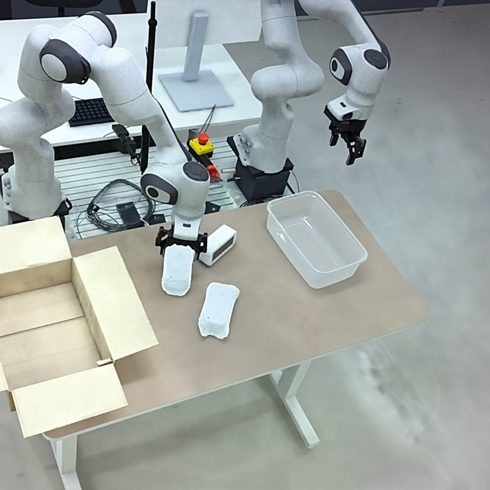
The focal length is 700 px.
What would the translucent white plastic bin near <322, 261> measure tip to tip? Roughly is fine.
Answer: 1 foot
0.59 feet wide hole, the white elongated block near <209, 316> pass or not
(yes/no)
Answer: yes
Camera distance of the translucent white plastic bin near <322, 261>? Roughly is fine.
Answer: 7 feet
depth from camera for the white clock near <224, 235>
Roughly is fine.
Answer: 7 feet
